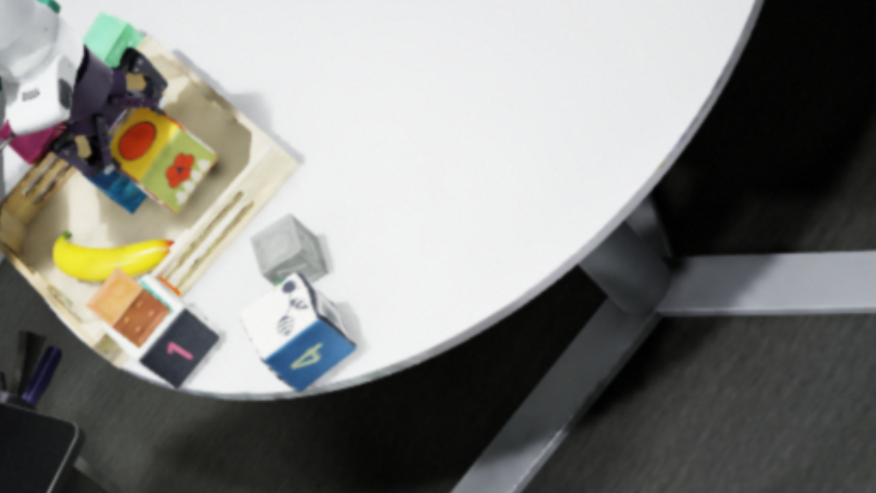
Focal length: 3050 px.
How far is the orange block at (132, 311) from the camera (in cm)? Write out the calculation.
Actual size ≈ 7.5 cm
Endpoints: (101, 286), (155, 330)
Size in the image = √((155 - 101)² + (330 - 286)²) = 70 px
Depth = focal length × actual size / size in the image = 3050 × 7.5 / 70 = 326.8 cm
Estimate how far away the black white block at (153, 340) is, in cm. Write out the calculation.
Actual size ≈ 8.3 cm
Endpoints: (135, 362), (186, 303)
Size in the image = √((186 - 135)² + (362 - 303)²) = 78 px
Depth = focal length × actual size / size in the image = 3050 × 8.3 / 78 = 324.6 cm
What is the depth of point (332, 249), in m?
3.27
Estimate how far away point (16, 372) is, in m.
3.52
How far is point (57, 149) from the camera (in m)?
3.27
